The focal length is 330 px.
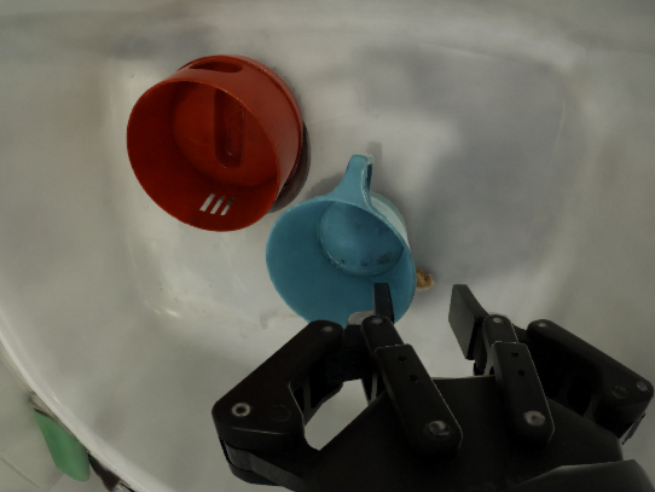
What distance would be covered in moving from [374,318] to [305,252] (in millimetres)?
134

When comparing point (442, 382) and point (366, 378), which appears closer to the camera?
point (442, 382)

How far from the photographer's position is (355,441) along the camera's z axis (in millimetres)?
68

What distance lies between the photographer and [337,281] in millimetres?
256

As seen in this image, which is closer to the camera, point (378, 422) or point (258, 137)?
point (378, 422)

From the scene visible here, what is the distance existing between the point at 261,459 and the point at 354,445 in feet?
0.078

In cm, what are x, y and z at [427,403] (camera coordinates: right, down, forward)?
(2.3, 3.7, 7.0)

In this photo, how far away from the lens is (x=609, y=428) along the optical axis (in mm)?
61

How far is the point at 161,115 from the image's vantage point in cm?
22.9

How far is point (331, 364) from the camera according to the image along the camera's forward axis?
4.40 inches

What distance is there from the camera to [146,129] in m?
0.217

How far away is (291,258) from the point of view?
236mm

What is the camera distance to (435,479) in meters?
0.055

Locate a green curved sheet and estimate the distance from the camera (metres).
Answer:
[53, 435], 0.278 metres

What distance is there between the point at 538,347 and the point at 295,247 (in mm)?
173

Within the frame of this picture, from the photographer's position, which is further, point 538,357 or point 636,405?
point 538,357

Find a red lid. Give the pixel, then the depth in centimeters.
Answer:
(177, 132), 25.2 centimeters

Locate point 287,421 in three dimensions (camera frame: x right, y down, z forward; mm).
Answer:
(-10, 42, 72)

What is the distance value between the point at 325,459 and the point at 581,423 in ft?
0.224
